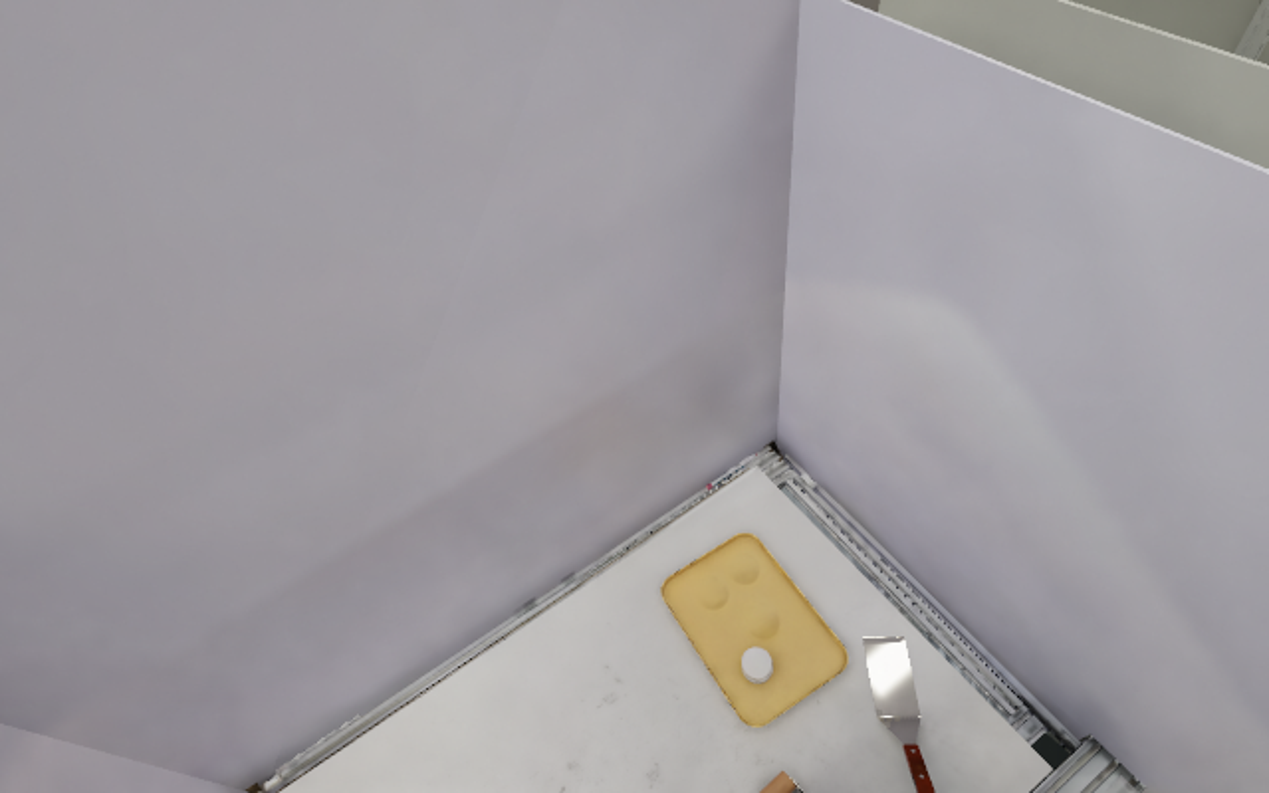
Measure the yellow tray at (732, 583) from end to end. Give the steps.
Physical span ≈ 31.3 cm
Endpoints: (705, 553), (803, 699)
Apparent span = √((803 − 705)² + (699 − 553)²) = 176 px
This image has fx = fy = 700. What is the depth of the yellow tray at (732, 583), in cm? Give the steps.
Depth = focal length × physical span ÷ apparent span = 700 × 31.3 ÷ 176 = 124.5 cm
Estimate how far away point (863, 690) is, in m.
1.193
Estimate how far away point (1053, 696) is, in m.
1.142
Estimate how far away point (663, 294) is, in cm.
101.4
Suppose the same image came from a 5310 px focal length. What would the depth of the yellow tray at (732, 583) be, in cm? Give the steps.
Depth = focal length × physical span ÷ apparent span = 5310 × 31.3 ÷ 176 = 944.3 cm
